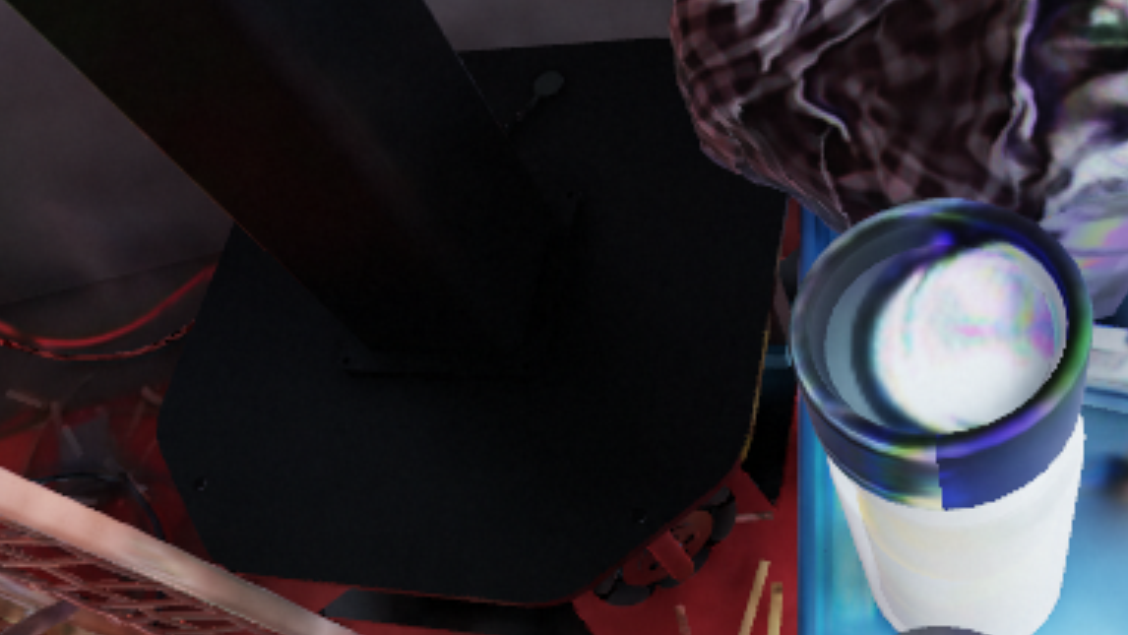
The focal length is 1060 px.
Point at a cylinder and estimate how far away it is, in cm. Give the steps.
Pixel: (881, 349)
Edge pixels: (940, 197), (940, 510)
Apparent size = 510 - 197 = 313 px
Actual size ≈ 8.4 cm
Distance = focal length · actual size / apparent size = 1060 · 8.4 / 313 = 28.4 cm
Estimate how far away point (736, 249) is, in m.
0.822
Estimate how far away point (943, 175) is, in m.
0.408
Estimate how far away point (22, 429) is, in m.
1.310
